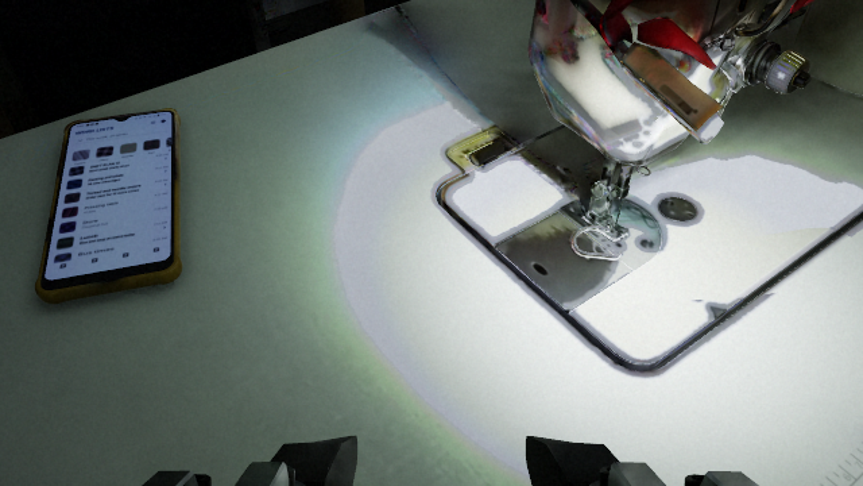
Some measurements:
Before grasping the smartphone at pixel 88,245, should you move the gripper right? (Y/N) N
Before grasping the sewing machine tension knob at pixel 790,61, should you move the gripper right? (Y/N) Y
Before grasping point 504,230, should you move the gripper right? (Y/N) Y
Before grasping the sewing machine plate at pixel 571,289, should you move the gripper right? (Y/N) Y
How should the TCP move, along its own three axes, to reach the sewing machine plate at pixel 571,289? 0.077 m right, 0.032 m up, 0.212 m forward
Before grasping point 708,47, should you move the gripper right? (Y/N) Y
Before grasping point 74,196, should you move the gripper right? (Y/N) N
